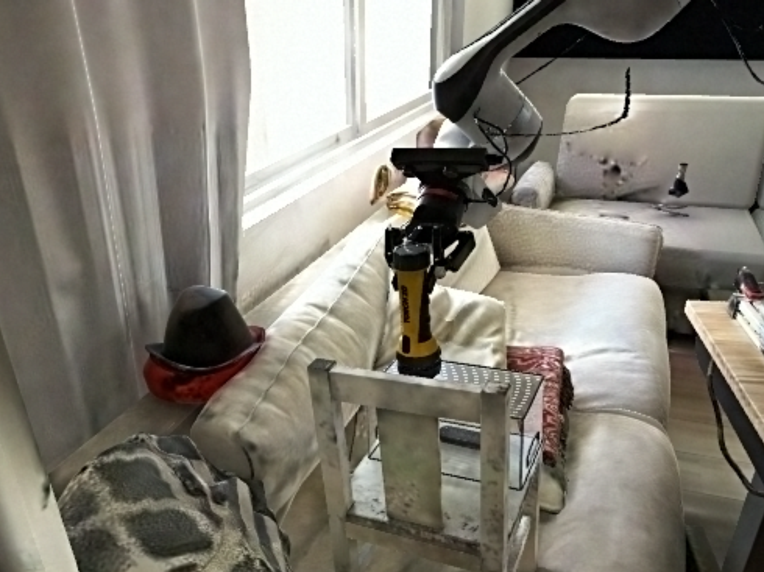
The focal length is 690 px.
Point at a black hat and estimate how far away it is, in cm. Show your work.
Position in the image: (198, 317)
Edges: (171, 311), (240, 358)
Apparent size = √((240 − 171)² + (358 − 311)²) = 83 px
Real size ≈ 14.3 cm
Distance = focal length × real size ÷ apparent size = 690 × 14.3 ÷ 83 = 118.9 cm
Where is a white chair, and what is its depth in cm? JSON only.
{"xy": [443, 519], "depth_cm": 98.2}
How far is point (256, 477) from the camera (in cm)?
109.5
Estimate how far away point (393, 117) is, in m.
2.517
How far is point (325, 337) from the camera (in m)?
1.362
